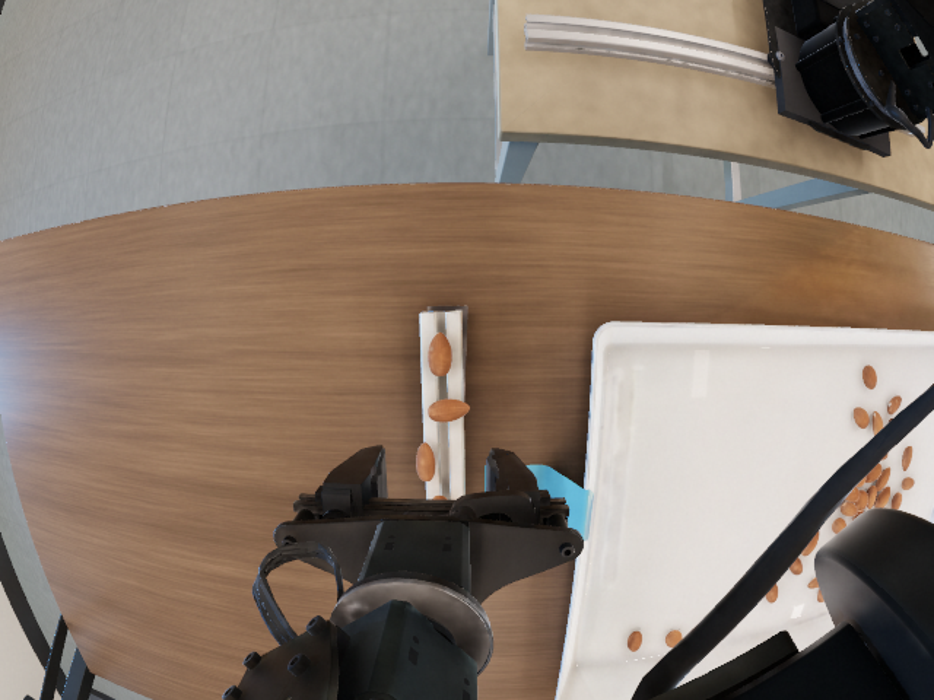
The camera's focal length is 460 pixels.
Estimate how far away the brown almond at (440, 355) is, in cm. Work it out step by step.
Actual size ≈ 2.0 cm
Edge pixels: (440, 332), (440, 375)
Apparent size = 375 − 332 = 43 px
Distance from the camera = focal length × actual size ÷ apparent size = 460 × 2.0 ÷ 43 = 21.4 cm
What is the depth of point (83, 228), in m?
0.23
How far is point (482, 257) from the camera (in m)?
0.23
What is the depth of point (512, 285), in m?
0.23
